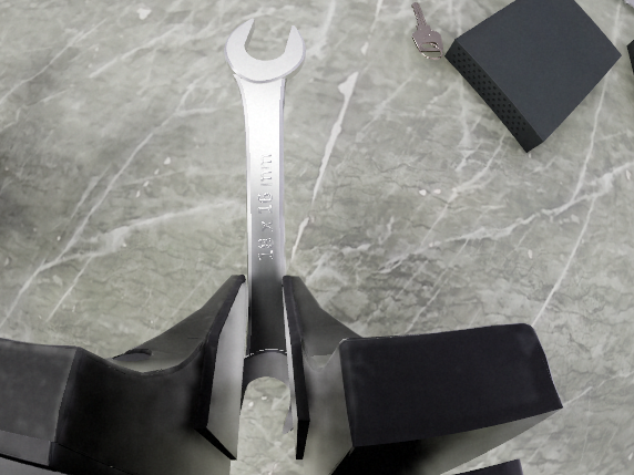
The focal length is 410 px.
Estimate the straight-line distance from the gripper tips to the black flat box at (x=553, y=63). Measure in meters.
around 0.28 m

